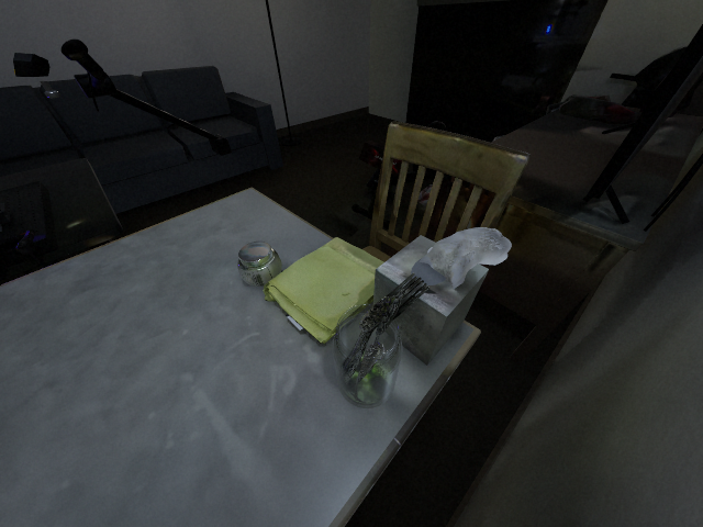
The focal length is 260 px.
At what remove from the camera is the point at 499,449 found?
2.785ft

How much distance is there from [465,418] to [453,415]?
0.04 meters

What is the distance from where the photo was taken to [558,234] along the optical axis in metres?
0.80

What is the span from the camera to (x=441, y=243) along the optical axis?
0.34 metres

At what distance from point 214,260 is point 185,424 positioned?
0.33 meters

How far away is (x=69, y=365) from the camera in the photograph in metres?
0.40

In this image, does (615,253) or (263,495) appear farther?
(615,253)

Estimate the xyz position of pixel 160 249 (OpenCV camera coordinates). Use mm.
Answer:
(-447, -32, 600)

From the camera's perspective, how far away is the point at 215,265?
1.830 ft

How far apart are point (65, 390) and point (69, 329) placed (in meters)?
0.13

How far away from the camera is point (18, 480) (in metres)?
0.30

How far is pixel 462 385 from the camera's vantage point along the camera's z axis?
1086mm

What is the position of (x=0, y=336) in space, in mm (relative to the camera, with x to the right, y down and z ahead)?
(-603, 126, 440)

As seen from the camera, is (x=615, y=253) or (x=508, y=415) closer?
(x=615, y=253)

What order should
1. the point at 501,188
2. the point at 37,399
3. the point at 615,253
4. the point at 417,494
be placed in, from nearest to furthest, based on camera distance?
the point at 37,399, the point at 501,188, the point at 615,253, the point at 417,494

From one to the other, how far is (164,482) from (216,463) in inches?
2.26

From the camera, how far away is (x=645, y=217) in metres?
0.72

